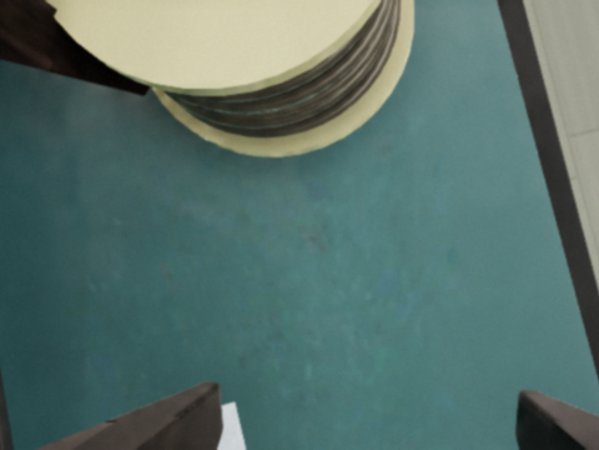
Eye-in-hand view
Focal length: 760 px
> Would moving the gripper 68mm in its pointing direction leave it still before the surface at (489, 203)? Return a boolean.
True
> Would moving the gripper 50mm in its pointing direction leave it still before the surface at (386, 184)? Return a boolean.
True
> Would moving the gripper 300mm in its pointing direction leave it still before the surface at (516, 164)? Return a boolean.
False
